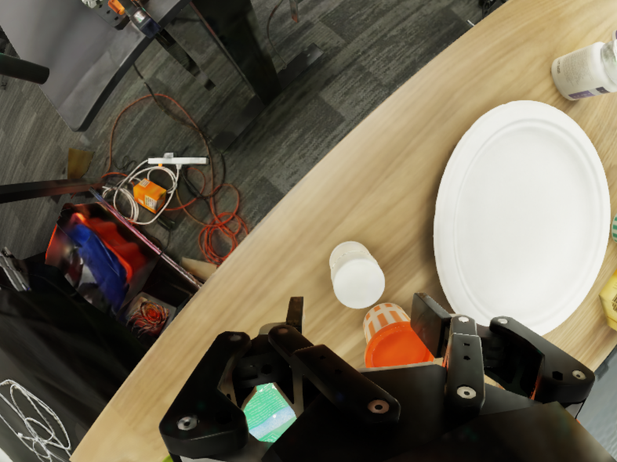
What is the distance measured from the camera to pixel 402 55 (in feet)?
3.816

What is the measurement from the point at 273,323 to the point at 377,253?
12.5cm

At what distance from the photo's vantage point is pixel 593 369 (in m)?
0.254

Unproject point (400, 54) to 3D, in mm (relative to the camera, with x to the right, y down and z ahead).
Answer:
(400, -803, 1163)

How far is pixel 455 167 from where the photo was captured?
0.647 feet

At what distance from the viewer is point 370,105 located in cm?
120.9

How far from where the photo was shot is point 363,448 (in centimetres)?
5.7

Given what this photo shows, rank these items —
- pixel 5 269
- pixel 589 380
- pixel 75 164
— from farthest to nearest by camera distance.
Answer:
pixel 75 164 → pixel 5 269 → pixel 589 380

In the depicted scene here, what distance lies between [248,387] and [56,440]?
0.803 metres

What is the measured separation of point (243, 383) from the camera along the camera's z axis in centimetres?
10.6

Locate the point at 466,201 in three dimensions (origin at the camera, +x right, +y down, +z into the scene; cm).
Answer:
(12.7, -2.6, 22.1)

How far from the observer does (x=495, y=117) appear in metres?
0.190

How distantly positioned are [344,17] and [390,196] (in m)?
1.321

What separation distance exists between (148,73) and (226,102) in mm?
463

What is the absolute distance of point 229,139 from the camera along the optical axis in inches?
46.79

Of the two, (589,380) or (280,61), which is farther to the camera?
(280,61)

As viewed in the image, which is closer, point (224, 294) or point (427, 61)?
point (224, 294)
